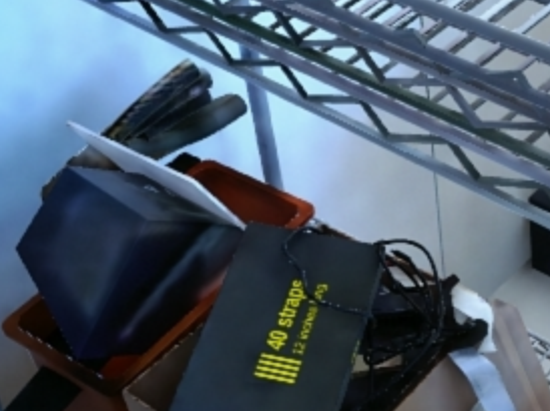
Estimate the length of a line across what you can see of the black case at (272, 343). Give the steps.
True span ≈ 16.0 cm
Edge pixels: (205, 322), (352, 368)
Span in pixels = √((352 − 205)² + (368 − 322)²) = 154 px
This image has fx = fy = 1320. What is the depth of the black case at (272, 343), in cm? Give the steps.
Depth = focal length × true span ÷ span in pixels = 1320 × 16.0 ÷ 154 = 137.1 cm
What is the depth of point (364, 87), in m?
0.69
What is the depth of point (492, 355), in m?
1.41
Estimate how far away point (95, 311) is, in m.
1.36
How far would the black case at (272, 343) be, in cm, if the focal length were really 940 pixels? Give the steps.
Depth = focal length × true span ÷ span in pixels = 940 × 16.0 ÷ 154 = 97.7 cm
